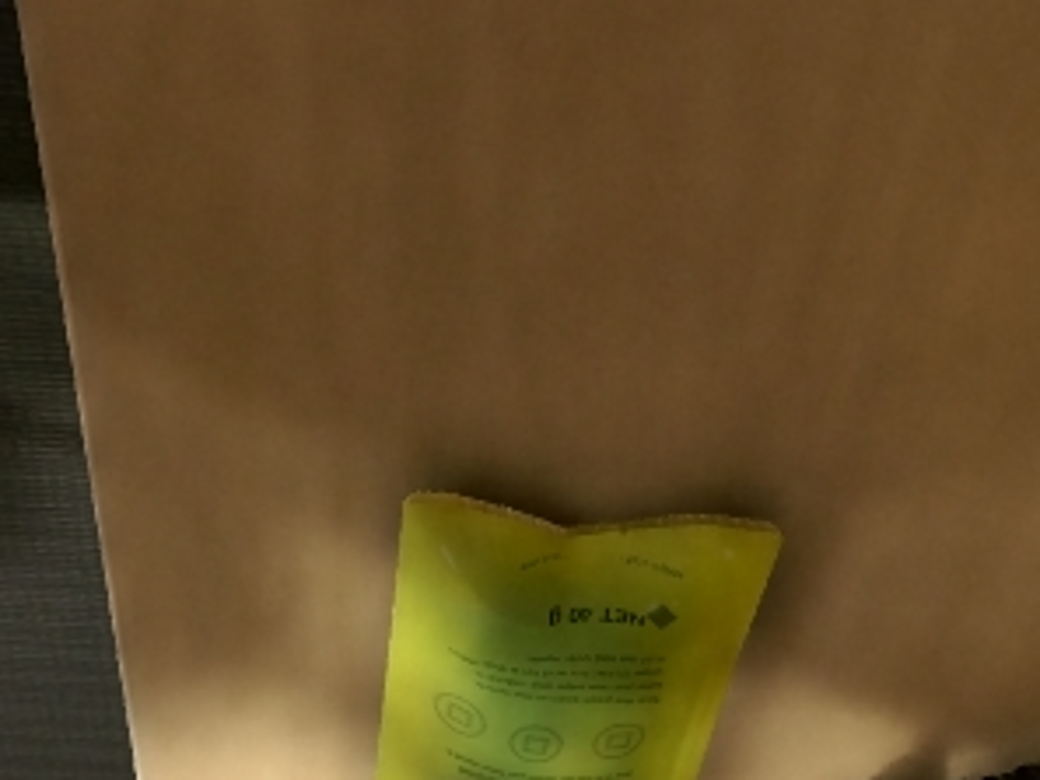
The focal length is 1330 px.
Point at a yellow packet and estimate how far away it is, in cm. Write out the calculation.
Position in the image: (551, 771)
Edges: (385, 675), (717, 712)
Size in the image = sqrt((717 - 385)^2 + (712 - 675)^2) = 334 px
Physical size ≈ 5.9 cm
Depth = focal length * physical size / size in the image = 1330 * 5.9 / 334 = 23.5 cm
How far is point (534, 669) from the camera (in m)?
0.220
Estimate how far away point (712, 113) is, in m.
0.179
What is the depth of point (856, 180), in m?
0.184
